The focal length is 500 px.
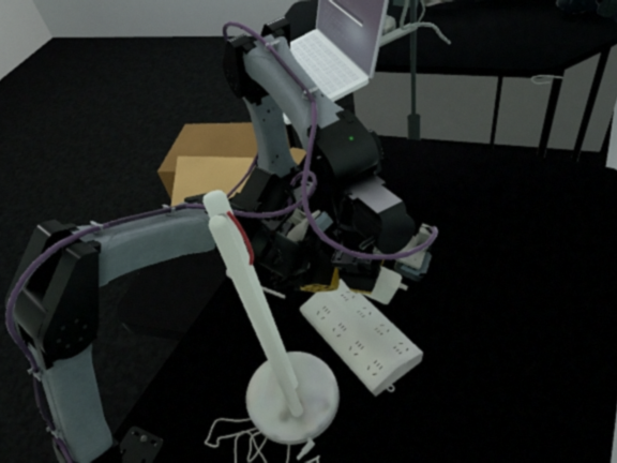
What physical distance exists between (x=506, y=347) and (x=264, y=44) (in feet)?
1.970

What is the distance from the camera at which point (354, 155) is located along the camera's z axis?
63.1 centimetres

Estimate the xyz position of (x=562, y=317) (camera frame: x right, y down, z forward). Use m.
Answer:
(0.414, 0.141, 0.855)

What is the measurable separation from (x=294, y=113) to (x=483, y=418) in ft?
1.716

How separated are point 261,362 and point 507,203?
58.1cm

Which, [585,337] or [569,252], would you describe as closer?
[585,337]

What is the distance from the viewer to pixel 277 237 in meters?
0.762

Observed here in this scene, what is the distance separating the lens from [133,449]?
78.5 centimetres

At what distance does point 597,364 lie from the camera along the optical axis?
0.795 metres

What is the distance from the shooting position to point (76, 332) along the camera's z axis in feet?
1.710

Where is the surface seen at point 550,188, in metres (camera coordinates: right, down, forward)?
(0.483, -0.087, 1.049)

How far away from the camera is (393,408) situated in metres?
0.791

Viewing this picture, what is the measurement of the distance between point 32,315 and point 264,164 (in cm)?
53.2

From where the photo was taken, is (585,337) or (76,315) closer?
(76,315)

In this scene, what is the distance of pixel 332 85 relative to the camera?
1.224 meters

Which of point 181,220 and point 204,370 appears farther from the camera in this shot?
point 204,370

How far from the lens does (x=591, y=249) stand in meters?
0.936
